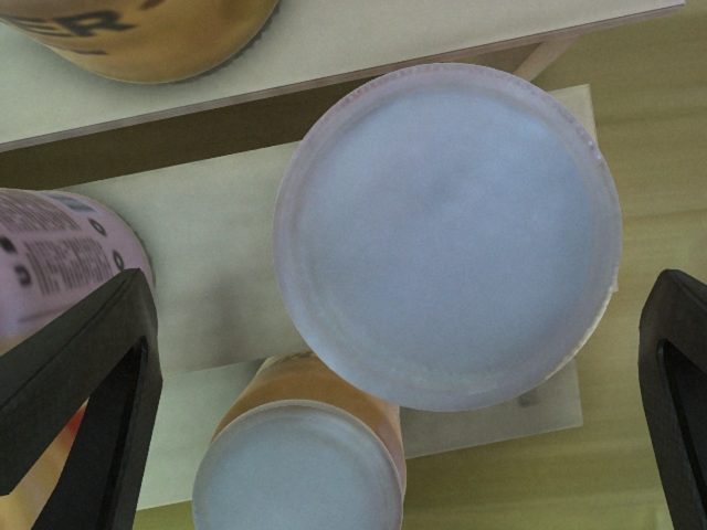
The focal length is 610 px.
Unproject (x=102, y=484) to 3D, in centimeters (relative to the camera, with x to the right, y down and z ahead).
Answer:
(-3.9, 3.4, 9.5)

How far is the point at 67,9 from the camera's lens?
88mm

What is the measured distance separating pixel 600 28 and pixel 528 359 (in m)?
0.080

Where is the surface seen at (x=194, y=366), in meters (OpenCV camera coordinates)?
(-0.053, 0.034, 0.203)

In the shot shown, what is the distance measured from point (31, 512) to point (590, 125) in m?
0.219

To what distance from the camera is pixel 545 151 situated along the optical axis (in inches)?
4.11

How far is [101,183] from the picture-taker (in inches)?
7.85

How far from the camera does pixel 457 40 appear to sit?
0.435 feet

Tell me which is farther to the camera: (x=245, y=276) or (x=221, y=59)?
(x=245, y=276)

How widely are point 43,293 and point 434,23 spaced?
0.104 metres

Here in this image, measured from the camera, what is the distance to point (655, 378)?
0.343 feet

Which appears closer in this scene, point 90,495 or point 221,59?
point 90,495

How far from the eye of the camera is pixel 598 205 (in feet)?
0.338

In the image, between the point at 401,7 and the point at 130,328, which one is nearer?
the point at 130,328

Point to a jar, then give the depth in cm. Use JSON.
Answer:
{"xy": [479, 294], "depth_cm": 10.6}

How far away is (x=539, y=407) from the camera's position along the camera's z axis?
261 mm

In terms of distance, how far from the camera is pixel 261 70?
0.442 feet
